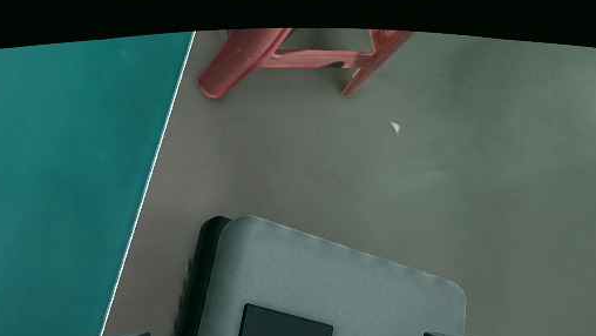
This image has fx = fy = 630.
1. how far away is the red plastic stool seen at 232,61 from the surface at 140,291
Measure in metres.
about 0.413 metres
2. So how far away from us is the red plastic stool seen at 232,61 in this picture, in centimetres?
about 108.7 centimetres
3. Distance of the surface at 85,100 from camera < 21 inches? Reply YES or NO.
YES
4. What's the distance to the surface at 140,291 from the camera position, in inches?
about 40.4 inches
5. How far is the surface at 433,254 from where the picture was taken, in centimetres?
about 135.6 centimetres
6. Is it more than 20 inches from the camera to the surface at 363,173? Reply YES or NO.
YES
